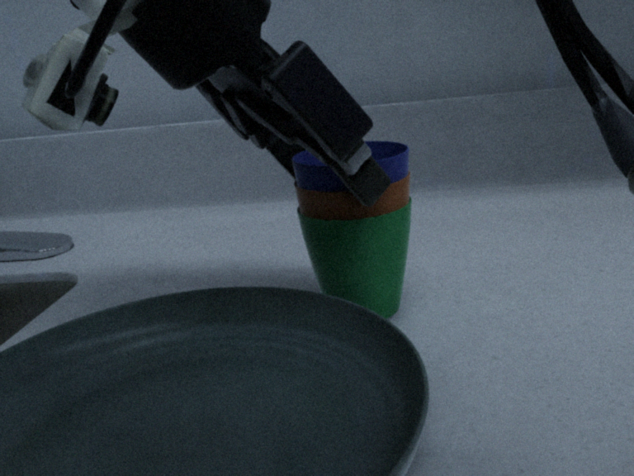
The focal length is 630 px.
Operator: Check whether the spot at (255, 416) lies at a greater depth than the green cup located at (375, 268).
A. Yes
B. No
Robot: B
Operator: Depth to the spot at (181, 430), please.
A. 50.4 cm
B. 79.8 cm
C. 31.8 cm
Robot: C
Operator: I'd like the distance from the camera to the spot at (621, 92).
A. 17.3 cm
B. 29.6 cm
Robot: A
Operator: Can you tell how far the spot at (143, 474) is from the camera?
A. 28.9 cm
B. 13.1 cm
C. 139.5 cm
D. 63.5 cm
Robot: A
Operator: Is distance camera to the spot at (70, 186) smaller than 200 cm?
A. No
B. Yes
Robot: B
Operator: Between the spot at (143, 474) and the green cup located at (375, 268), how far is it?
A. 4.1 cm
B. 8.7 cm
C. 18.6 cm
D. 1.9 cm
Robot: C
Operator: Say whether the spot at (418, 184) sits closer to the lens than the spot at (223, 392) does.
A. Yes
B. No
Robot: B
Operator: How distant is the spot at (621, 92) from the spot at (418, 184)?
A. 56.2 cm
B. 117.7 cm
C. 26.8 cm
Robot: A
